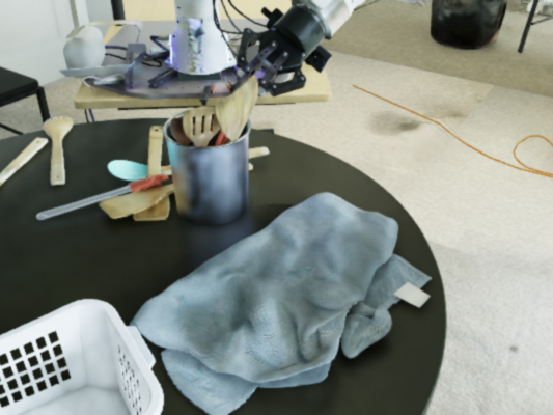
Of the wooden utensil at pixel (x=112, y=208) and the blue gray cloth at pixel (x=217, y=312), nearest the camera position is the blue gray cloth.
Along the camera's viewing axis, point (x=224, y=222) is 105 cm out.
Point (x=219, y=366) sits 77 cm from the camera.
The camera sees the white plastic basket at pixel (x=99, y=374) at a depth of 75 cm.
